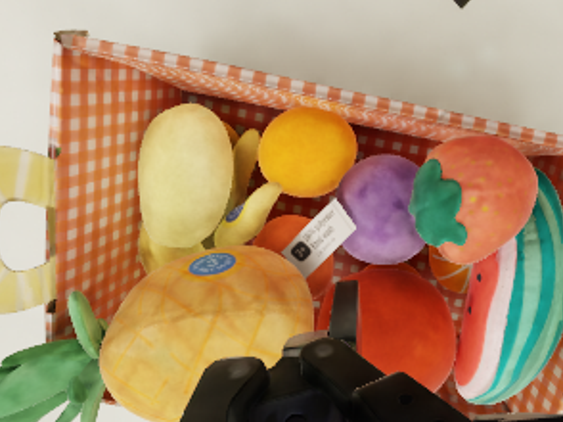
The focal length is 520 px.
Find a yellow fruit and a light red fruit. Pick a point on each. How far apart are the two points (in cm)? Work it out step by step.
Yellow fruit: pixel (213, 211), depth ≈ 27.4 cm
Light red fruit: pixel (475, 187), depth ≈ 20.7 cm
Offset in the image plane ≈ 12.3 cm
Depth offset = 27.4 - 20.7 = 6.7 cm
Total distance = sqrt(offset in the image plane^2 + depth offset^2) = sqrt(12.3^2 + 6.7^2) = 14.0 cm
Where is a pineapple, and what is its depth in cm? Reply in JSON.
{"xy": [157, 357], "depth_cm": 22.0}
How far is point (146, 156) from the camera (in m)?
0.262
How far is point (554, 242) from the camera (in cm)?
23.6
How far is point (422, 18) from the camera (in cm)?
30.3
